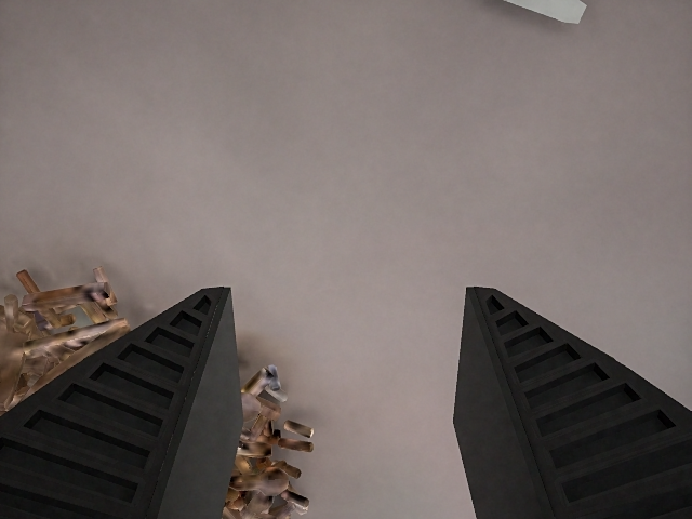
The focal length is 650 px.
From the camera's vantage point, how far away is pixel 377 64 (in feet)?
0.451

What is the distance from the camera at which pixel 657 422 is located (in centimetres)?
7.6

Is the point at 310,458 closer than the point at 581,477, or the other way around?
the point at 581,477

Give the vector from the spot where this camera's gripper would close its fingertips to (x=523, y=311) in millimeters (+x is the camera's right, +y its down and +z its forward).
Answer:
(25, -8, -13)

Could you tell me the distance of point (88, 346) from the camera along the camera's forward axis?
0.493 ft

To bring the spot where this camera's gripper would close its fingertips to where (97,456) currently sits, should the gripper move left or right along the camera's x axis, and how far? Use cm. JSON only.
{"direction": "left", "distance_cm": 2.7}

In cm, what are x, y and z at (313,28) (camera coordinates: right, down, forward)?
(-0.7, -4.8, 13.4)

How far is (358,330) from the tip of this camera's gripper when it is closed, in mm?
63

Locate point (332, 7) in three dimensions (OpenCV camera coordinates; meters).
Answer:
(-0.003, -0.051, 0.132)

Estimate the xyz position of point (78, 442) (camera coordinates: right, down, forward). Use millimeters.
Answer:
(-30, 21, 73)

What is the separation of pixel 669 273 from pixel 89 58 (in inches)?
5.67

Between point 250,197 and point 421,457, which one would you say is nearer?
point 250,197

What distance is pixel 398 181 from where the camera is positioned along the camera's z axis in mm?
150

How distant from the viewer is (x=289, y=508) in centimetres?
19.1

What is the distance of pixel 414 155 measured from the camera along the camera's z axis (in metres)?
0.147

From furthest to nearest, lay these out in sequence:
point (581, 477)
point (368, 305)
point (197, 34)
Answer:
point (368, 305)
point (197, 34)
point (581, 477)

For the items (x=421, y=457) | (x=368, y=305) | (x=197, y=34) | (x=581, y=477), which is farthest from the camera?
(x=421, y=457)

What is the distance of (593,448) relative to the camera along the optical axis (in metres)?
0.072

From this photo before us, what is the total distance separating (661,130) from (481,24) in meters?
0.048

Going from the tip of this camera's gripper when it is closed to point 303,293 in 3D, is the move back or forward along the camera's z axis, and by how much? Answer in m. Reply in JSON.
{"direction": "forward", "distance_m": 0.058}

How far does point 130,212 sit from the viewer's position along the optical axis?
153mm

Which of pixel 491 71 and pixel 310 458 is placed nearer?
pixel 491 71

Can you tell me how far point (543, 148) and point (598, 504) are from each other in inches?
3.85

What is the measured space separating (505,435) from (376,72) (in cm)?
8.7

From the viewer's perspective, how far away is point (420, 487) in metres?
0.196

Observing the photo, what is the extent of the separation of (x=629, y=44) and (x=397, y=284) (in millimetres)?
74

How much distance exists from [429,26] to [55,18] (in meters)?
0.077
